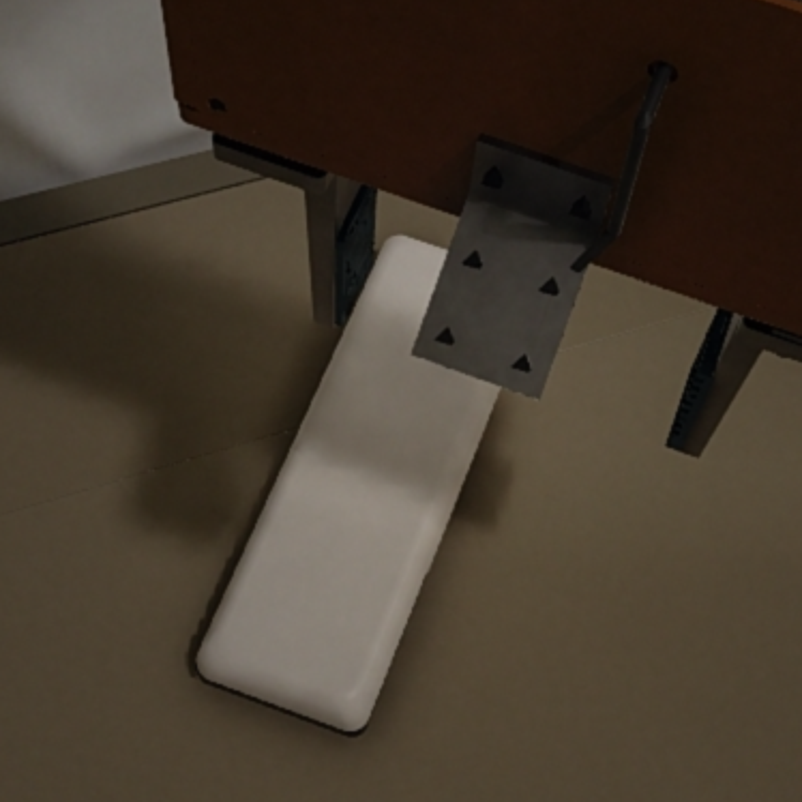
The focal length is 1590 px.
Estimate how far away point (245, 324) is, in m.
0.55
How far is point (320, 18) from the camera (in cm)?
28.8
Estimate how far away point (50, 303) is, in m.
0.55
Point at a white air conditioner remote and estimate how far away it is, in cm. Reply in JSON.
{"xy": [299, 620], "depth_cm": 47.8}
